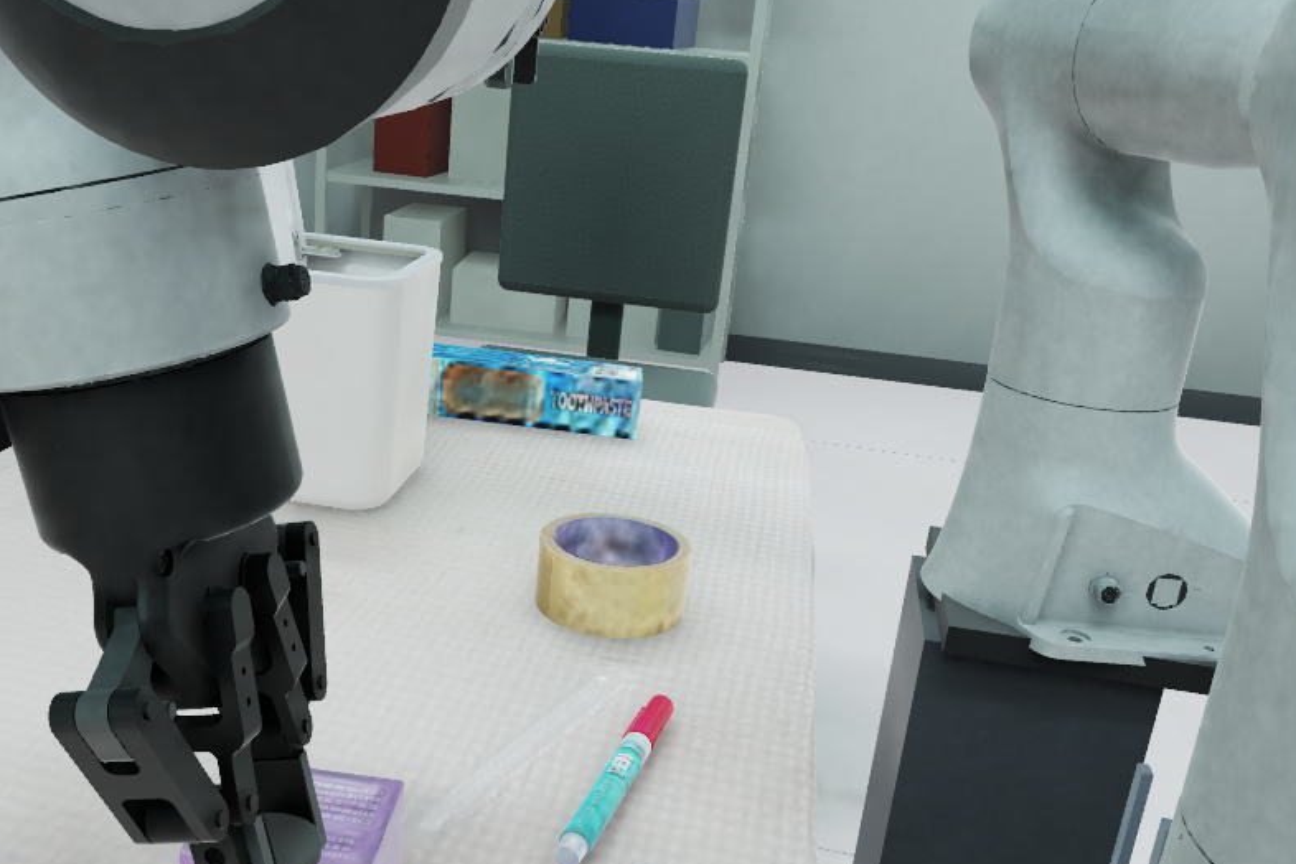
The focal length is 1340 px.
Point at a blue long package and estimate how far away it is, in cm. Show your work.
Location: (596, 409)
Edge pixels: (530, 426), (539, 355)
Apparent span = sqrt((539 - 530)^2 + (426 - 355)^2) = 72 px
True span: about 6.5 cm
Distance from the camera = focal length * true span / apparent span = 1340 * 6.5 / 72 = 121.0 cm
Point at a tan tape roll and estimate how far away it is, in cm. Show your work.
Location: (652, 559)
Edge pixels: (537, 568), (687, 582)
Apparent span = sqrt((687 - 537)^2 + (582 - 568)^2) = 151 px
True span: about 8.9 cm
Distance from the camera = focal length * true span / apparent span = 1340 * 8.9 / 151 = 79.0 cm
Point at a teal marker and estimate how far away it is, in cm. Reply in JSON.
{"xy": [619, 779], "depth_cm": 61.7}
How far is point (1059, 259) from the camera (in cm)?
75.8
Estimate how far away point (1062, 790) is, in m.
0.83
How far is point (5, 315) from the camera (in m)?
0.33
